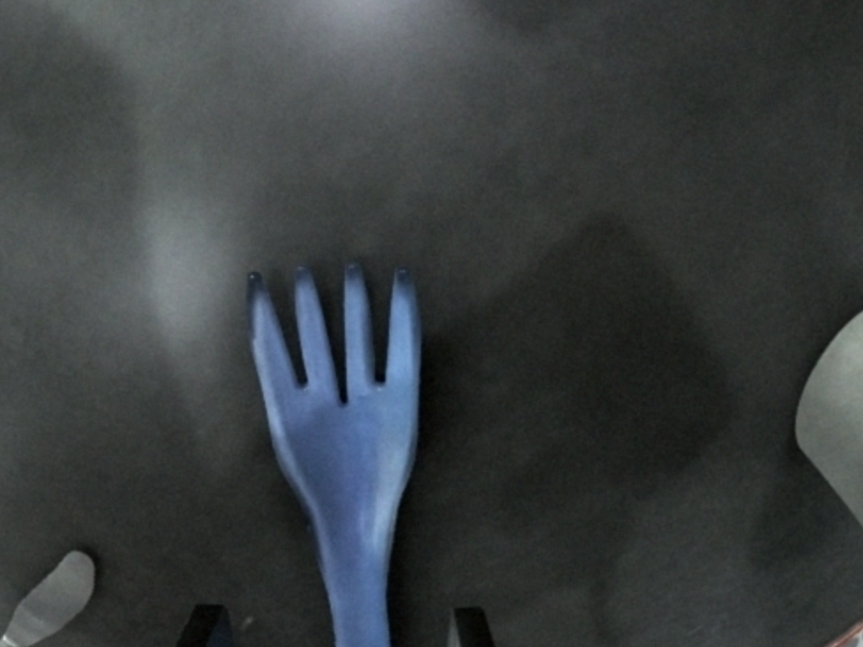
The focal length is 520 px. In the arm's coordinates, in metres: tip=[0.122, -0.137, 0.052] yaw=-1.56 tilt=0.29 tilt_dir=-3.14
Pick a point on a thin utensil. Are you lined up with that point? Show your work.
Thin utensil: pixel (64, 587)
Spot straight below the gripper: (345, 572)
Error right in the picture ≈ -0.094 m
Error up in the picture ≈ -0.030 m
Picture right, in the arm's axes = (cos(yaw), sin(yaw)) = (cos(-1.56), sin(-1.56)) = (0.011, -1.000)
Picture up, in the arm's axes = (-sin(yaw), cos(yaw)) = (1.000, 0.011)
Move = error right * picture right + error up * picture up = -0.094 * (0.011, -1.000) + (-0.030) * (1.000, 0.011) = (-0.031, 0.094) m
New position = tip + move = (0.122, -0.137) + (-0.031, 0.094) = (0.091, -0.043) m
Distance to move = sqrt((-0.031)^2 + 0.094^2) = 0.099 m
Lined up (within 0.02 m)? 0.099 >= 0.02, so no
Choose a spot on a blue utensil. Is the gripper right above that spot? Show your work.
Blue utensil: pixel (319, 449)
Spot straight below the gripper: (345, 572)
Error right in the picture ≈ -0.004 m
Error up in the picture ≈ 0.035 m
Picture right, in the arm's axes = (cos(yaw), sin(yaw)) = (cos(-1.56), sin(-1.56)) = (0.011, -1.000)
Picture up, in the arm's axes = (-sin(yaw), cos(yaw)) = (1.000, 0.011)
Move = error right * picture right + error up * picture up = -0.004 * (0.011, -1.000) + 0.035 * (1.000, 0.011) = (0.035, 0.004) m
New position = tip + move = (0.122, -0.137) + (0.035, 0.004) = (0.157, -0.133) m
Distance to move = sqrt(0.035^2 + 0.004^2) = 0.035 m
Lined up (within 0.02 m)? 0.035 >= 0.02, so no
